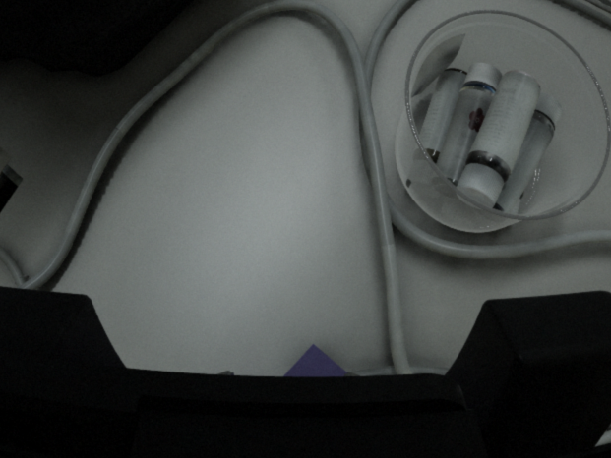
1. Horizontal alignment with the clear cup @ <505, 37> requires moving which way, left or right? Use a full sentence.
For alignment with the clear cup @ <505, 37>, the direction of travel is right.
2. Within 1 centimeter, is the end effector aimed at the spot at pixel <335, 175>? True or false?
False.
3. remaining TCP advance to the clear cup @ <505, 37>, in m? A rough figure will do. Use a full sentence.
For the fingertips to be even with the clear cup @ <505, 37>, the arm must advance 0.15 meters.
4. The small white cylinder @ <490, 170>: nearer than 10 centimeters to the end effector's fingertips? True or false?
False.
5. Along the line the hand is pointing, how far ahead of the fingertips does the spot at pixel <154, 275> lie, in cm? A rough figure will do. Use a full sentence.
Along the gripper's pointing direction, the spot at pixel <154, 275> lies ahead of the fingertips by 11 centimeters.
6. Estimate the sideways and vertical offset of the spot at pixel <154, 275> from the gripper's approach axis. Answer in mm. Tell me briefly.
Go 80 millimeters left and 44 millimeters down.
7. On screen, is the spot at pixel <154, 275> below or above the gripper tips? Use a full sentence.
The spot at pixel <154, 275> appears above the gripper tips in the photo.
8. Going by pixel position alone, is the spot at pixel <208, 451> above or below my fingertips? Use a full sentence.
In the shot, the spot at pixel <208, 451> is below the fingertips.
